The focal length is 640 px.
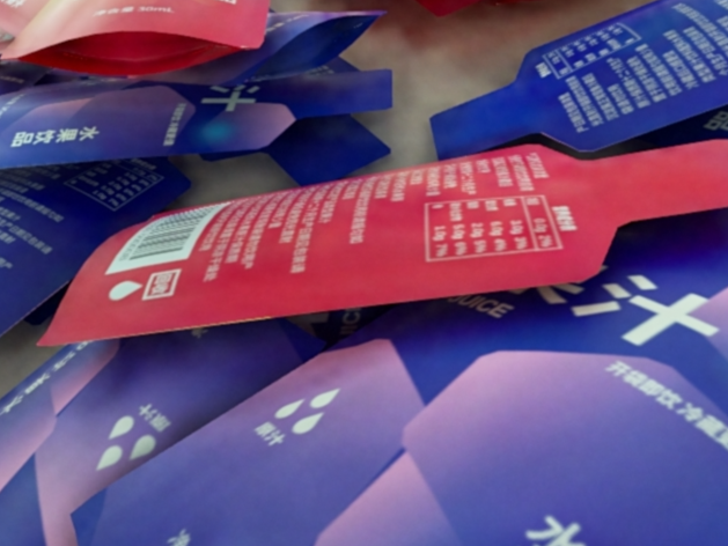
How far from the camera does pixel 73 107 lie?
7.42 inches

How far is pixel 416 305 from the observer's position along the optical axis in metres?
0.119

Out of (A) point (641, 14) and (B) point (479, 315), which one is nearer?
(B) point (479, 315)

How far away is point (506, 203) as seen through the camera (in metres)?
0.123

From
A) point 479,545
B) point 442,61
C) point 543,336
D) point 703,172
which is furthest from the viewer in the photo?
point 442,61

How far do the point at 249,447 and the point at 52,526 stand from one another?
0.038 meters

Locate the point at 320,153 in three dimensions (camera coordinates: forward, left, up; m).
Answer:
(0.195, 0.014, 0.036)

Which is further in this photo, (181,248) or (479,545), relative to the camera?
(181,248)

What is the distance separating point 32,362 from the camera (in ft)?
0.506

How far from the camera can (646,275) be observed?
109mm

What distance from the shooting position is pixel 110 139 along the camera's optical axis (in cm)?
17.6

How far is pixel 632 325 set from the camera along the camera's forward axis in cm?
9.7

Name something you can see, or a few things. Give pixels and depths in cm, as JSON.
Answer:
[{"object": "blue pouch", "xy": [649, 80], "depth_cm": 16.6}, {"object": "red pouch", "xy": [401, 237], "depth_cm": 11.8}]

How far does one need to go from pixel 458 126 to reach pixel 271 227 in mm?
84

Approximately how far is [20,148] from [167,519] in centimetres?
13.9

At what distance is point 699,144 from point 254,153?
12.0 cm

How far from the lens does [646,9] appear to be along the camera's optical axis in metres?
0.196

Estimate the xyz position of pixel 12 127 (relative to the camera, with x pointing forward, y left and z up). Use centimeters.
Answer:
(18.4, 10.6, 4.4)
